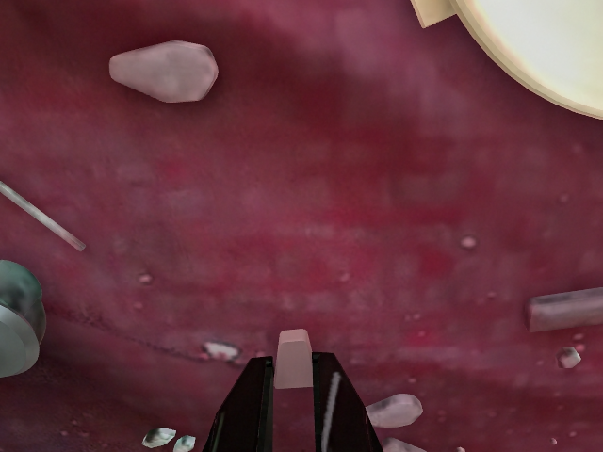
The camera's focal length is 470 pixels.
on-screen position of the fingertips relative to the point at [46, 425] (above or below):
above
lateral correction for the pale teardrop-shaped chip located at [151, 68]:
left 2.5 centimetres
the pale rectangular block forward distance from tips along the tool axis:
0.9 centimetres
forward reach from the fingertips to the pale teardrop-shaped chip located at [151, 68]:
1.9 centimetres
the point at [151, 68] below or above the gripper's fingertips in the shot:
above
